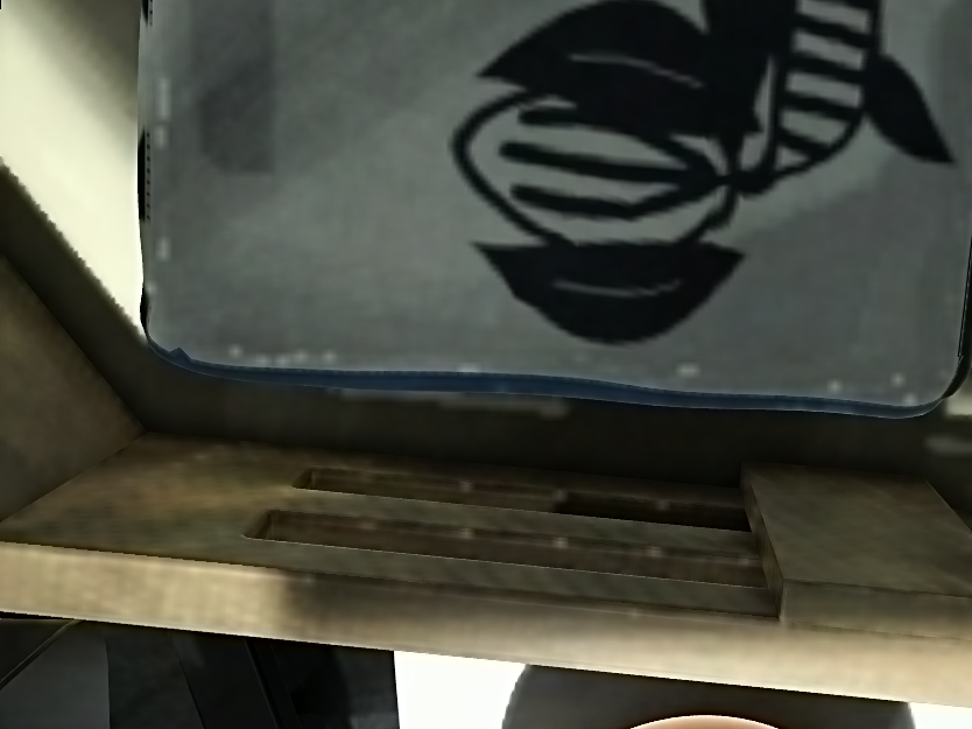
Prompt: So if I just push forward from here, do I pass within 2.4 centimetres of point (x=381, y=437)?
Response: no

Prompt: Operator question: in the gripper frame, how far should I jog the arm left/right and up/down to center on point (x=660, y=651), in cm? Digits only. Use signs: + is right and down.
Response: [0.4, 2.4]

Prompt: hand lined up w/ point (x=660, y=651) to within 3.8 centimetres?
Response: yes

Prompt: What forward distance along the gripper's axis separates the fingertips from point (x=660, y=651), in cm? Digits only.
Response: 6.0

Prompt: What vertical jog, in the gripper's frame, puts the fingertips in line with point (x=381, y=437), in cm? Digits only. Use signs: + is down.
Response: 1.1

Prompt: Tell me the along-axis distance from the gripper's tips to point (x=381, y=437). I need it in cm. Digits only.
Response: 11.1

